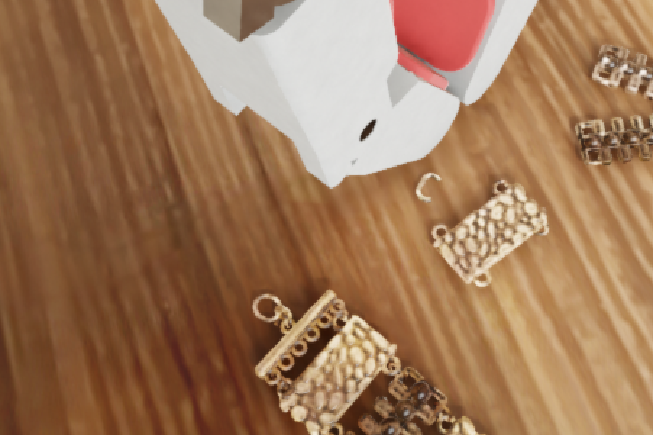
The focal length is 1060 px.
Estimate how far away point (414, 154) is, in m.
0.270
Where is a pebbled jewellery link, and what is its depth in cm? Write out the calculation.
Position in the image: (478, 238)
Endpoints: (450, 265), (526, 198)
Size in pixels = sqrt((526 - 450)^2 + (265 - 198)^2) = 101 px
True size: about 2.7 cm
Depth = focal length * true size / size in pixels = 1060 * 2.7 / 101 = 28.3 cm
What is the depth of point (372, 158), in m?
0.245
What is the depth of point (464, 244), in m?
0.267
